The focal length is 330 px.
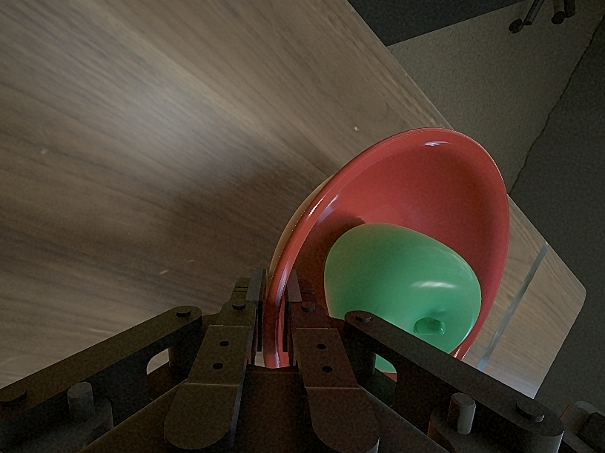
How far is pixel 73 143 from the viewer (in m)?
0.165

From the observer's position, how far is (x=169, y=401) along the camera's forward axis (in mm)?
71

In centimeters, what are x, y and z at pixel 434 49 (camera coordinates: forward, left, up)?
(145.1, -55.0, 75.0)

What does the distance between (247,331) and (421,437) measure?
0.155ft

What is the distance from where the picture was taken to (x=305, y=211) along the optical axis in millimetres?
121

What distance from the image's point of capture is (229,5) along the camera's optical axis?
0.192m

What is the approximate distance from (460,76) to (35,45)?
176.2 centimetres

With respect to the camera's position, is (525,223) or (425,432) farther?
(525,223)

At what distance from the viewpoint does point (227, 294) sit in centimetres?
23.5

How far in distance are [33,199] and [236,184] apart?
0.114 metres

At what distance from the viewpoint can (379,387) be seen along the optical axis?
10.9 centimetres

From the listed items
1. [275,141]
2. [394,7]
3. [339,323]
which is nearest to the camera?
[339,323]

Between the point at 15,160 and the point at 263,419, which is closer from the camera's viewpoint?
the point at 263,419

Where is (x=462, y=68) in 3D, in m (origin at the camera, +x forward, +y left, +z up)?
(1.567, -0.718, 0.720)

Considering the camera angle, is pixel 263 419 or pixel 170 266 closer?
pixel 263 419

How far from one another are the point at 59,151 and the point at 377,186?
175 millimetres

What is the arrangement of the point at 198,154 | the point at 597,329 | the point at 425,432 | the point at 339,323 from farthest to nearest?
1. the point at 597,329
2. the point at 198,154
3. the point at 339,323
4. the point at 425,432

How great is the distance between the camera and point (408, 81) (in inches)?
11.01

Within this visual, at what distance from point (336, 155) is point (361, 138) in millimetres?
27

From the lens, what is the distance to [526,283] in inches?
18.53

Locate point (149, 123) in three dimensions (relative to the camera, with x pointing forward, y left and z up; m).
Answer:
(0.183, 0.089, 0.060)

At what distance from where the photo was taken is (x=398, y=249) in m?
0.145

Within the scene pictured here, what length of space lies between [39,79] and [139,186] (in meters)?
0.069
